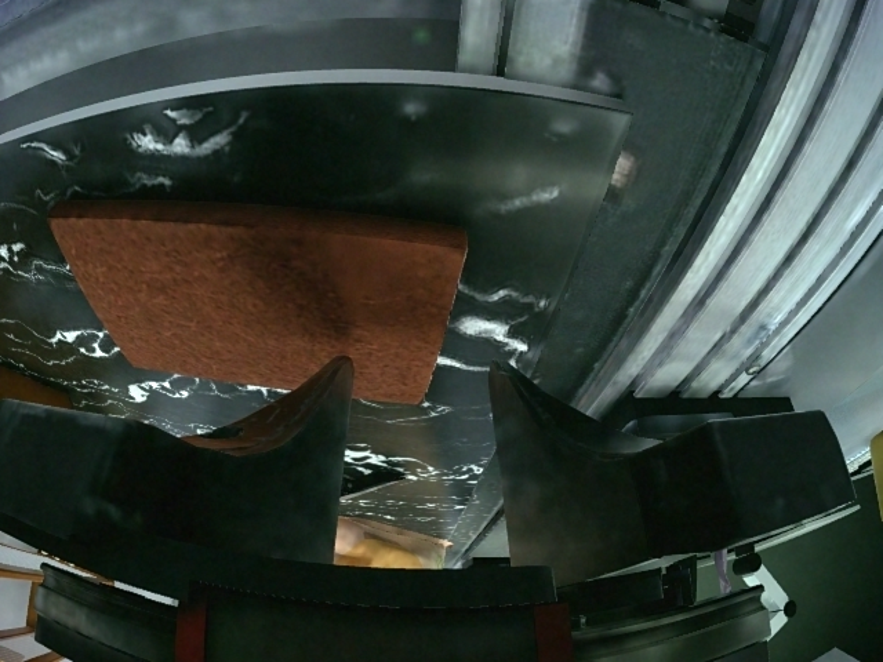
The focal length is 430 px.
- sideways alignment to the black bag clip at (371, 480) (mm; count left as positive): 48
- nearest fingertip candidate the point at (589, 171) vs the point at (382, 497): point at (589, 171)
- L/R of the point at (188, 69) w.r.t. gripper: left
- forward distance from the gripper tips along the gripper's axis to the black bag clip at (371, 480) (mm): 22
- fingertip approach offset of the point at (188, 69) (mm): 66
